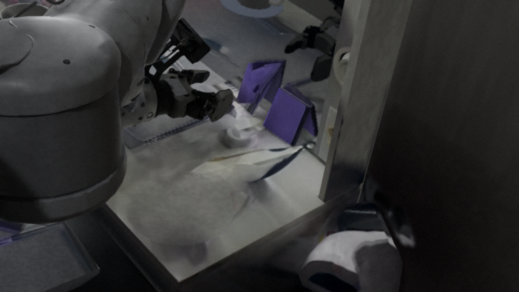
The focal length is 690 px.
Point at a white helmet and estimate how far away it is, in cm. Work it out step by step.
Position in the image: (347, 241)
Edges: (317, 237), (399, 286)
Size in the image = √((399 − 317)² + (286 − 237)²) = 96 px
Real size ≈ 15.4 cm
Depth = focal length × real size / size in the image = 690 × 15.4 / 96 = 110.7 cm
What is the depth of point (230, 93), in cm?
114.8
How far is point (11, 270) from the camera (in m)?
0.919
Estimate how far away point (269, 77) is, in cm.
121.6
